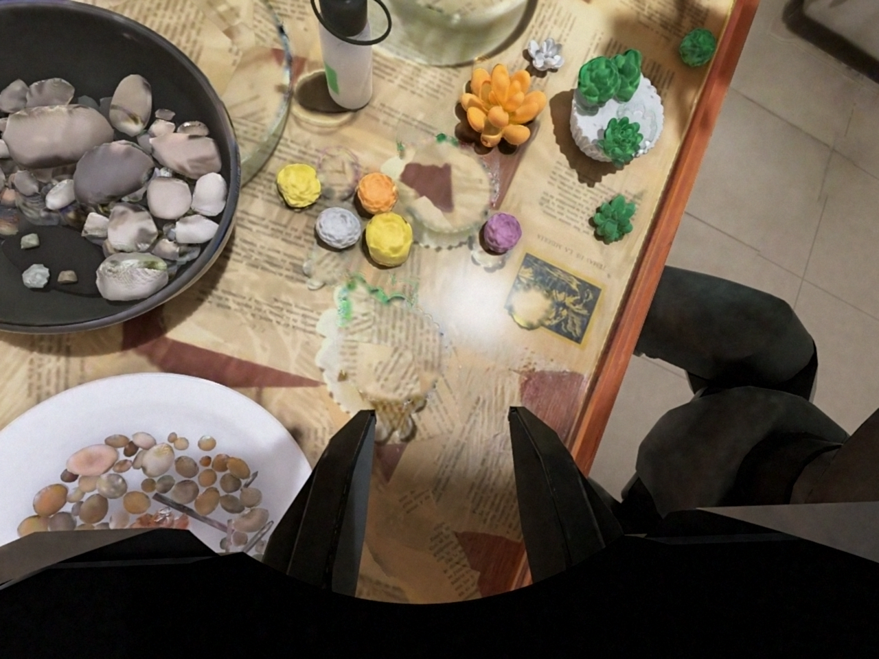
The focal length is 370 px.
the green succulent at column 625, row 137 side relative to gripper (left/right) ... right
the orange-tan stone at column 43, row 505 horizontal side vs hand ... left
finger-to-large orange succulent at column 511, row 103 gap ... 214 mm
gap fingertips the yellow crumpled ball at column 292, row 182 ... 182 mm
